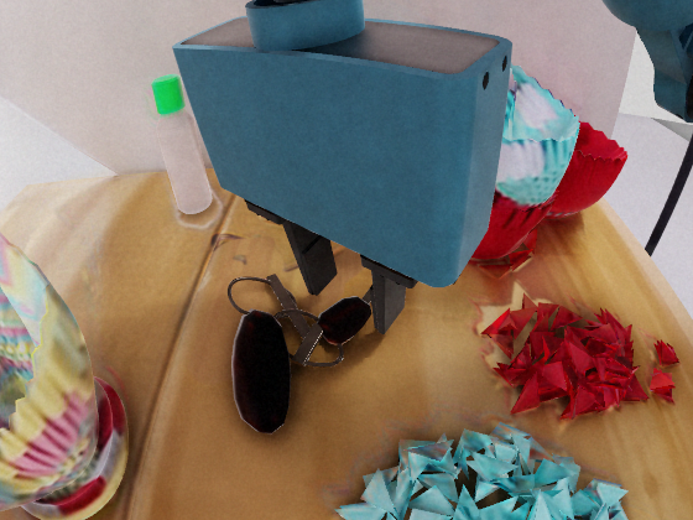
What's nearer the camera in this picture, point (655, 27) or the translucent container seen at (191, 196)?
Point (655, 27).
What's the depth to point (239, 55)? Use mm.
123 mm.
If I'm looking through this camera, how far away is point (400, 348)? Use mm.
239 mm.
